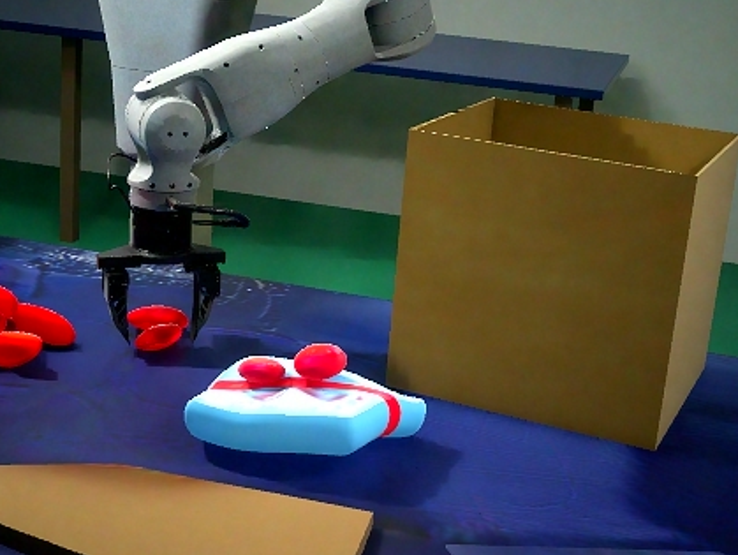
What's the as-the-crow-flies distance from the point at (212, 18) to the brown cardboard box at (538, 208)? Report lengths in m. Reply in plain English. In the real scene, the point at (212, 18) and the brown cardboard box at (538, 208) are separated by 0.66 m, point to point.
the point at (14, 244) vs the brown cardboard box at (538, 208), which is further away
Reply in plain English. When the point at (14, 244) and the brown cardboard box at (538, 208) are compared by camera distance, the farther is the point at (14, 244).
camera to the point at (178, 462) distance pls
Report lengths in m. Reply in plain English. The distance between the lens and the point at (178, 462) is 1.32 m.
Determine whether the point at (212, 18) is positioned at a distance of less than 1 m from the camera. no
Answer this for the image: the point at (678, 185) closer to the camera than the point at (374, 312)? yes
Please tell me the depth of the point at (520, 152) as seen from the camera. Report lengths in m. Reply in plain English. Seen from the camera, the point at (520, 152) lies at a depth of 1.41 m.
